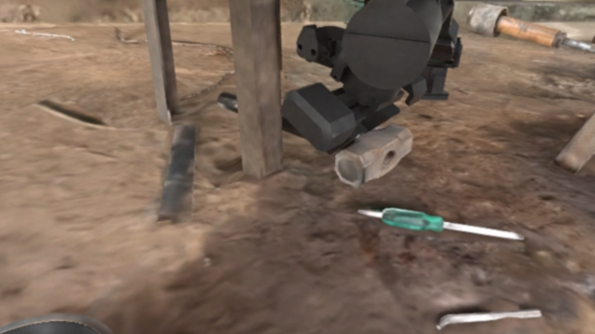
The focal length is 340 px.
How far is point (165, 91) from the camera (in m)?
0.524
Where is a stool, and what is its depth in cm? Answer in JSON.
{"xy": [257, 62], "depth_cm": 36.0}
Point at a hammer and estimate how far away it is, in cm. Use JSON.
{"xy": [362, 159], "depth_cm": 33.4}
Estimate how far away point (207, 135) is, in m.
0.534
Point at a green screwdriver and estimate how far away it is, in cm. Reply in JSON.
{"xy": [433, 222], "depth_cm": 34.4}
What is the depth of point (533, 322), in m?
0.262
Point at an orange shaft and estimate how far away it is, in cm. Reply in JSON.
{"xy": [515, 30], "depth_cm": 151.5}
